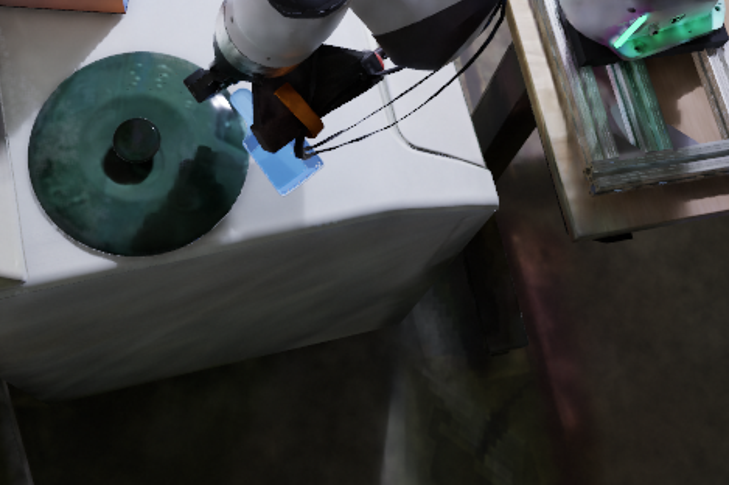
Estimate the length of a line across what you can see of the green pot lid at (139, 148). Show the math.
Actual size ~ 24.3 cm
Endpoints: (139, 51), (139, 256)
Size in the image = 256 - 51 = 205 px
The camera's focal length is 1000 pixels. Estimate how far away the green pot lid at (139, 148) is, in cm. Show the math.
Depth = focal length * actual size / size in the image = 1000 * 24.3 / 205 = 118.5 cm
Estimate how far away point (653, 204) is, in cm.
129.9
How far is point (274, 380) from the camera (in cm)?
198.5
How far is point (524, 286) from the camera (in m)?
2.10
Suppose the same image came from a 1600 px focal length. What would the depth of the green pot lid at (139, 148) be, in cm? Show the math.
Depth = focal length * actual size / size in the image = 1600 * 24.3 / 205 = 189.7 cm
